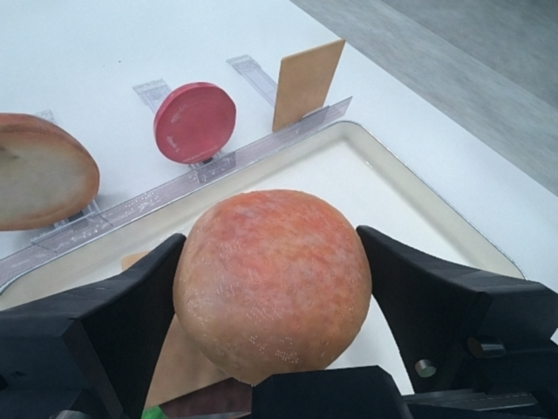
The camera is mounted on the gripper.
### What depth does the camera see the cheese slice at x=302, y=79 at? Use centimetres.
23.9 cm

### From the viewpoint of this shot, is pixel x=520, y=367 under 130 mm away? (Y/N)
Y

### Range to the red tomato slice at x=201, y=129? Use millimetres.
206 mm

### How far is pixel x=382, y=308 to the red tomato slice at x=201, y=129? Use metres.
0.196 m

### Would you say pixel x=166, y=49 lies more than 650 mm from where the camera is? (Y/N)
N

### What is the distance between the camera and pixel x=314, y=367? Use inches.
3.3 in

